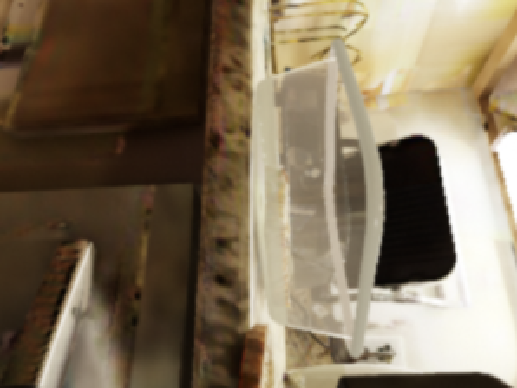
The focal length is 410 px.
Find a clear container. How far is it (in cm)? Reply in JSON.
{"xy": [339, 163], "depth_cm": 19.2}
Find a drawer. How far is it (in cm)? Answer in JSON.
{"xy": [143, 75], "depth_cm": 31.6}
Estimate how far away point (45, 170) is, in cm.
31.4
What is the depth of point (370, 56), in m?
0.872
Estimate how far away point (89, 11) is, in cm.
35.4
